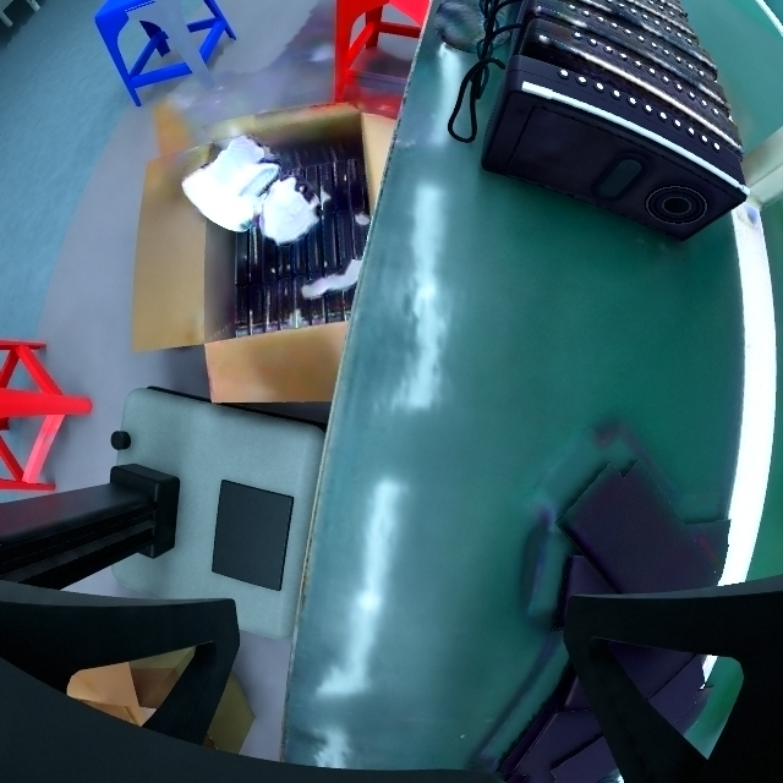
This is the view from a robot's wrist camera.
For a straight-on approach to the spot at (782, 248), shift the end effector 369 millimetres to the right and 206 millimetres up.
For the jaws to reach the spot at (697, 98), they need to travel 191 millimetres to the right, 249 millimetres up and 42 millimetres forward.
Pointing the TCP at the spot at (696, 65) means moving it in the image up.
For the fingertips to be even with the flat black cover seen at (604, 534), the arm must advance 108 millimetres.
To line up with the flat black cover seen at (604, 534), the gripper must shift right.
Seen from the wrist camera, the spot at (696, 65) is offset from the fingertips by 222 millimetres to the right.
The z-distance from the camera to the spot at (696, 65) is 156 millimetres.
